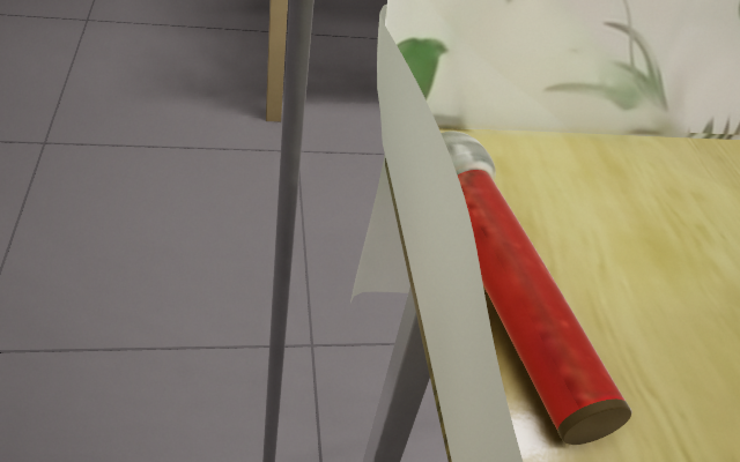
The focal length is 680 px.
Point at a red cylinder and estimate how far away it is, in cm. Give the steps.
Location: (509, 251)
Endpoints: (491, 300), (548, 271)
Apparent size = √((548 − 491)² + (300 − 271)²) = 64 px
True size ≈ 3.9 cm
Distance from the camera = focal length × true size ÷ apparent size = 680 × 3.9 ÷ 64 = 41.4 cm
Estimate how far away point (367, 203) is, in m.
1.622
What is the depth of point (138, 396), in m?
1.182
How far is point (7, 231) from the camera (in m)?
1.408
